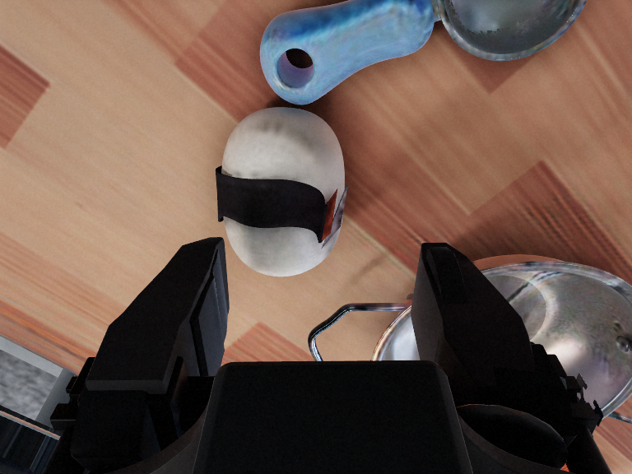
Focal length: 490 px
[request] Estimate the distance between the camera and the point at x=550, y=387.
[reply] Approx. 8.5 cm.
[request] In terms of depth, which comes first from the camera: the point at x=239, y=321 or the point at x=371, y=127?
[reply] The point at x=371, y=127.
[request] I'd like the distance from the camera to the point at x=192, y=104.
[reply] Approx. 15.3 cm.
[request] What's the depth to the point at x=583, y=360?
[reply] Approx. 19.9 cm.
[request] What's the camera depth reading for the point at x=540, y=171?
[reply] Approx. 16.7 cm.
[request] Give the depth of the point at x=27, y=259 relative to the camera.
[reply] Approx. 18.4 cm.
